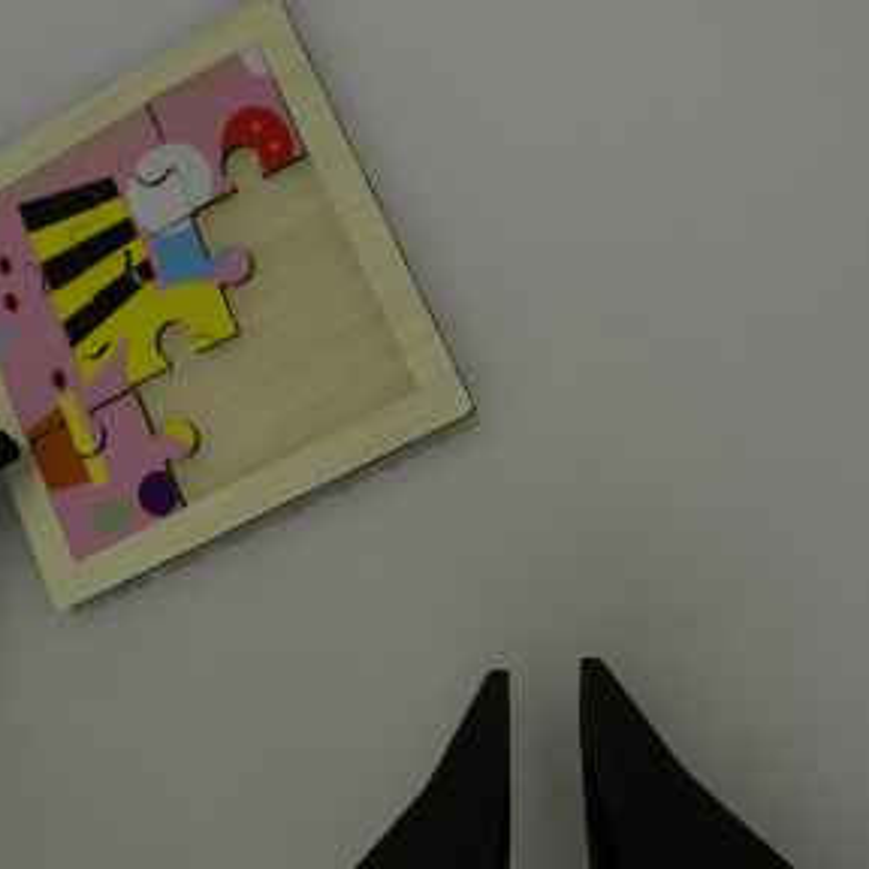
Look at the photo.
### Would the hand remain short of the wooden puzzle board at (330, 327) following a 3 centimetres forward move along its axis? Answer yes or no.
yes

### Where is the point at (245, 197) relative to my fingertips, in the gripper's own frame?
left 6.7 centimetres, then up 6.9 centimetres, then forward 8.0 centimetres

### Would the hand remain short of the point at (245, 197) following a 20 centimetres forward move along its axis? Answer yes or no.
no

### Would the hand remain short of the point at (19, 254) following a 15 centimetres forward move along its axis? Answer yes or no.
no

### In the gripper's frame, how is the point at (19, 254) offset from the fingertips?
left 12.3 centimetres, then up 5.6 centimetres, then forward 8.0 centimetres

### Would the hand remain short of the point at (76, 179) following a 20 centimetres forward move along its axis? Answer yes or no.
no

